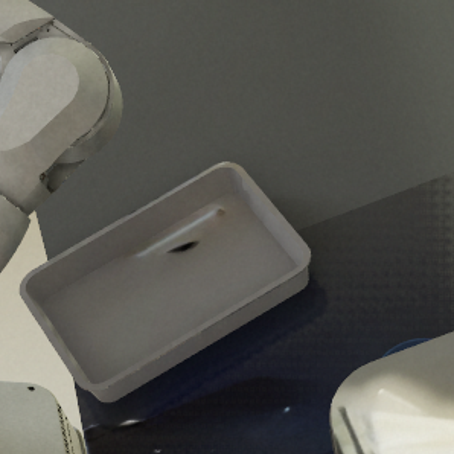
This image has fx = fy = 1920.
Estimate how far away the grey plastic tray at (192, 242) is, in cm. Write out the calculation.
Real size ~ 30.1 cm
Opposite edges: (53, 347), (280, 212)
Apparent size = sqrt((280 - 53)**2 + (347 - 212)**2) = 264 px
Depth = focal length * real size / apparent size = 1920 * 30.1 / 264 = 218.9 cm
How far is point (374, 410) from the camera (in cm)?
156.0
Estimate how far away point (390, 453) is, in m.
1.527
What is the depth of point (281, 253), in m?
2.209
